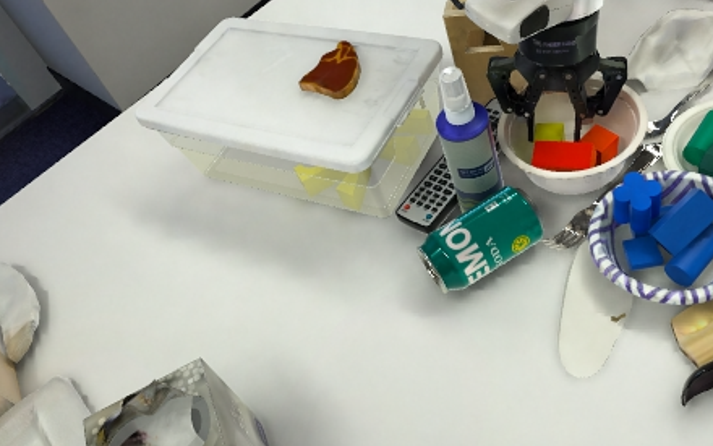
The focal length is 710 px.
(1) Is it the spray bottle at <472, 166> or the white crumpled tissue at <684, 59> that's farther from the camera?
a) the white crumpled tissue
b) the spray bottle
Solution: a
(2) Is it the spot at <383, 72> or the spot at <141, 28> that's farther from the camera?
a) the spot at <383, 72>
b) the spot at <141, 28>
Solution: b
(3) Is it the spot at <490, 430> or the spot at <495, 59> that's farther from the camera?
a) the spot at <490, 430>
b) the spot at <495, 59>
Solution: b
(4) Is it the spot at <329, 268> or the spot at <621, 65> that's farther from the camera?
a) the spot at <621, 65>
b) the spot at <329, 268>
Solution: b
